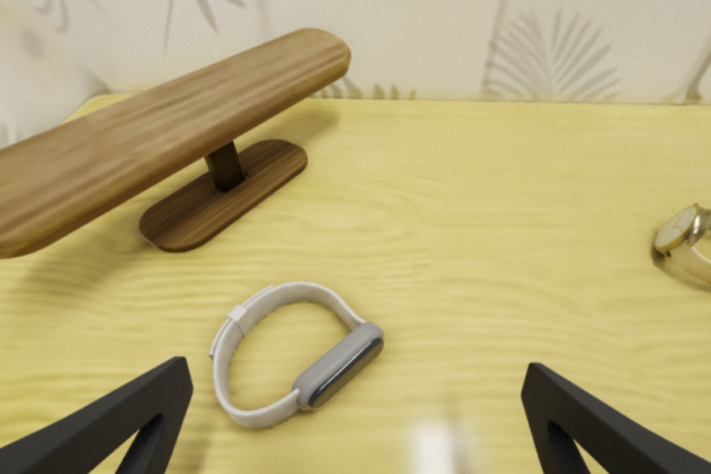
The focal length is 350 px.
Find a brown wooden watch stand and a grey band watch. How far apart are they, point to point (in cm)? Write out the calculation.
Brown wooden watch stand: at (29, 179), depth ~ 15.8 cm
Grey band watch: at (347, 366), depth ~ 15.1 cm
Gap in the image plane ~ 16.5 cm
Depth gap = 15.8 - 15.1 = 0.7 cm
Distance = sqrt(gap in the image plane**2 + depth gap**2) = sqrt(16.5**2 + 0.7**2) = 16.5 cm
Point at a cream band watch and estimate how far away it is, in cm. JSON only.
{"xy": [677, 230], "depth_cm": 20.3}
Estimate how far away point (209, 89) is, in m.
0.216
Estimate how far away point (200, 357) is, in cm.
17.3
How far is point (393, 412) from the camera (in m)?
0.155
